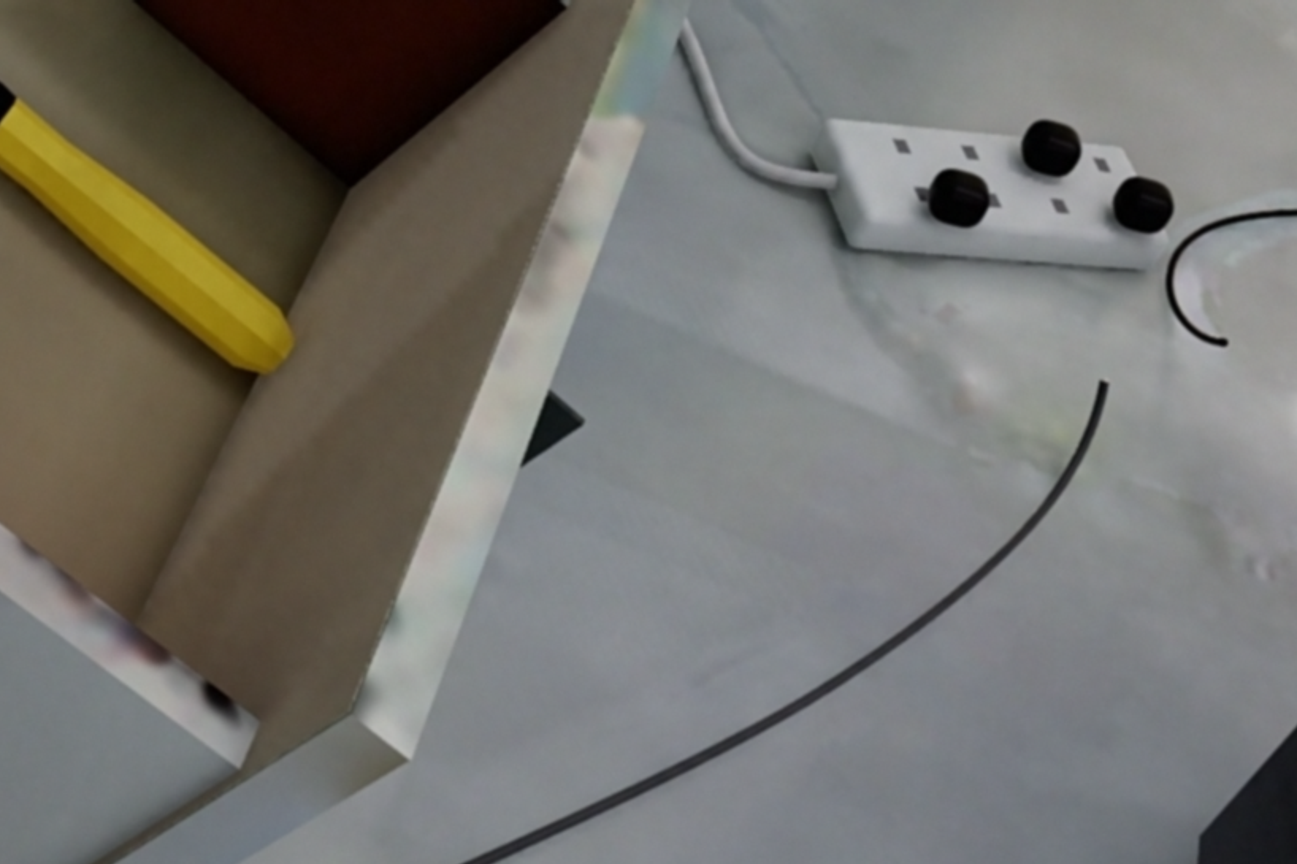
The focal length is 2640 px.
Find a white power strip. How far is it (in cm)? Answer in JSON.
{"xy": [885, 179], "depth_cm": 151.2}
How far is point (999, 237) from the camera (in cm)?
152.7
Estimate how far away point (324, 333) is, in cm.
69.0
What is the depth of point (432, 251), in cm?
66.1
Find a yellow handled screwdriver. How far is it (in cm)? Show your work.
Pixel: (129, 238)
Edges: (41, 201), (81, 152)
Size in pixels = √((81 - 41)² + (201 - 152)²) = 63 px
Real size ≈ 1.6 cm
Distance = focal length × real size / size in pixels = 2640 × 1.6 / 63 = 67.0 cm
